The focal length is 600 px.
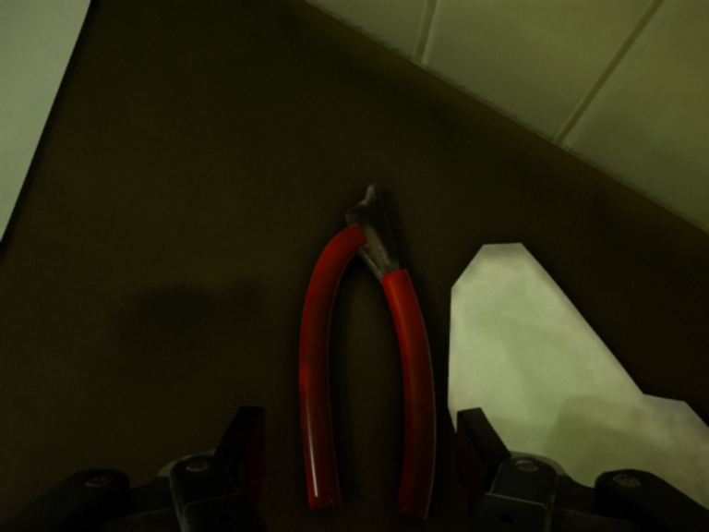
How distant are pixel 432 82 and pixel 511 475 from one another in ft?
0.630

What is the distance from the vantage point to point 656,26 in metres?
0.219

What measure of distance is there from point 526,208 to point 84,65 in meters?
0.201

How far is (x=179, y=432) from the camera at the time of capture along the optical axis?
0.700ft

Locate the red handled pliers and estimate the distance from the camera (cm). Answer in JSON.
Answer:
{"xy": [411, 333], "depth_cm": 21.9}

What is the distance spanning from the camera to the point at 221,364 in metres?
0.222

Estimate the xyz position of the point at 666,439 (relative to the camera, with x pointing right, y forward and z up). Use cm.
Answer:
(11.1, 21.4, -6.2)

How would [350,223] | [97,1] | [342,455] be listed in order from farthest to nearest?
[97,1] > [350,223] > [342,455]

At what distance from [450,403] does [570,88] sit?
0.491ft

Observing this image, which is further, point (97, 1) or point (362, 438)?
point (97, 1)

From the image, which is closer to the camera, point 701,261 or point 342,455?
point 342,455

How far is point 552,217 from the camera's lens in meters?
0.250

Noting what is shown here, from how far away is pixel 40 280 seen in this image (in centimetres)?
22.9

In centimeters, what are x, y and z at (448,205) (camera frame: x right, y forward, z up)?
(3.9, 24.9, 2.5)

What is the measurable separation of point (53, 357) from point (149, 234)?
5.8cm

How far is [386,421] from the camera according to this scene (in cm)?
21.8

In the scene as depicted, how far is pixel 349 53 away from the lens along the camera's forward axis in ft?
0.891

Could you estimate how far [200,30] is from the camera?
0.890 feet
